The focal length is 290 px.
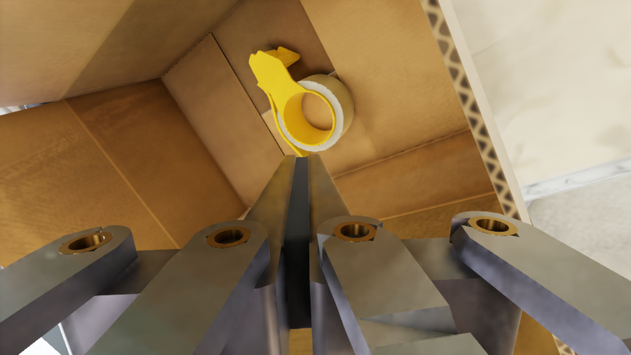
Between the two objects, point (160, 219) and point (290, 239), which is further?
point (160, 219)

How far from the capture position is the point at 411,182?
12.29 inches

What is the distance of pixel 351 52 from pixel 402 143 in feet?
0.454

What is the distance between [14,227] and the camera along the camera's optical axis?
0.316 meters

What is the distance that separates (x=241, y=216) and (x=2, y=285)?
0.540m

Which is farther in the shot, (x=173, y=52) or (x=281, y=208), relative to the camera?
(x=173, y=52)

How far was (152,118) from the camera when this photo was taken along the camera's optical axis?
473 mm

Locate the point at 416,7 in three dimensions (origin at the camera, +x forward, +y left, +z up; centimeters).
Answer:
(32.3, -11.3, 19.0)

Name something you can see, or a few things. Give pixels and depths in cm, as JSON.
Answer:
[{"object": "yellow tape dispenser", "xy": [286, 97], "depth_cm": 37.4}]

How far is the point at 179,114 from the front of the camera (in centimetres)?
51.6

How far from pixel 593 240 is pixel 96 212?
1478 mm

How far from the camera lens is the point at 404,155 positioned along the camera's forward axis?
1.300ft

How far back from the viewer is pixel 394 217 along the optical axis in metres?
0.267

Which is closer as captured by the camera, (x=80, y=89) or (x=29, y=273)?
(x=29, y=273)

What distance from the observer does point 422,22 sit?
32.8cm

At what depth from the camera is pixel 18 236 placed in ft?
1.038

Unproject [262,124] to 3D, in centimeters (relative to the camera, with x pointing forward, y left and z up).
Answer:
(47.4, 8.7, 8.7)

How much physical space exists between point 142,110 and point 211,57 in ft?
0.459
